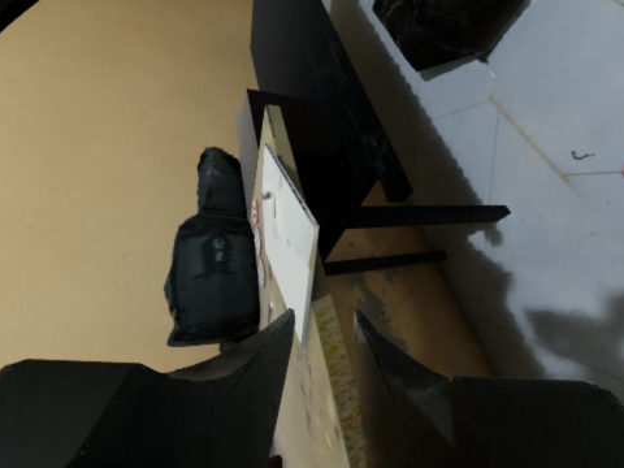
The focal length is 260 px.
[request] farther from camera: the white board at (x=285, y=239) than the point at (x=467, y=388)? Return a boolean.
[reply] True
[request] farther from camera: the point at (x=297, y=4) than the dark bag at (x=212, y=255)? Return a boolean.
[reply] True
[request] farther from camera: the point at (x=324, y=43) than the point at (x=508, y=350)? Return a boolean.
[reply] False
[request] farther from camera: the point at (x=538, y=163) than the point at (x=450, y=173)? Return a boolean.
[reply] False
